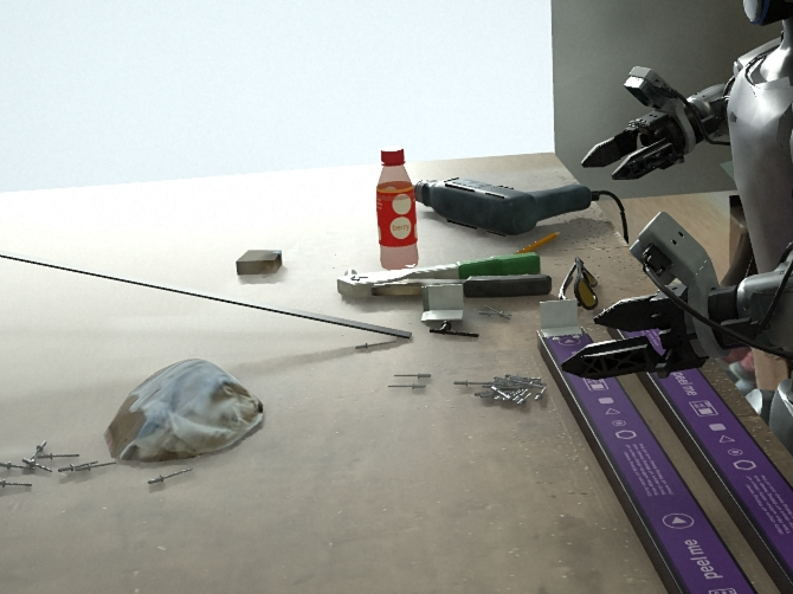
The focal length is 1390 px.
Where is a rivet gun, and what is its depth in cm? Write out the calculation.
Location: (491, 283)
Endpoints: (337, 285), (528, 274)
Span in the image = √((528 - 337)² + (285 - 274)²) = 191 px
Actual span ≈ 24.6 cm
Distance = focal length × actual span / span in the image = 1390 × 24.6 / 191 = 179.0 cm
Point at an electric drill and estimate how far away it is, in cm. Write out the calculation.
Location: (465, 210)
Endpoints: (423, 204), (575, 211)
Span in the image = √((575 - 423)² + (211 - 204)²) = 152 px
Actual span ≈ 24.1 cm
Distance = focal length × actual span / span in the image = 1390 × 24.1 / 152 = 220.4 cm
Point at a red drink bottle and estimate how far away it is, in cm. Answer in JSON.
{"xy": [389, 217], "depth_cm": 184.3}
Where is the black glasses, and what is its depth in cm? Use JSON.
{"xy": [585, 294], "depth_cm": 169.2}
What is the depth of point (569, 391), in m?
1.392
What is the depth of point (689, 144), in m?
1.649
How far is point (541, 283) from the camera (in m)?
1.735
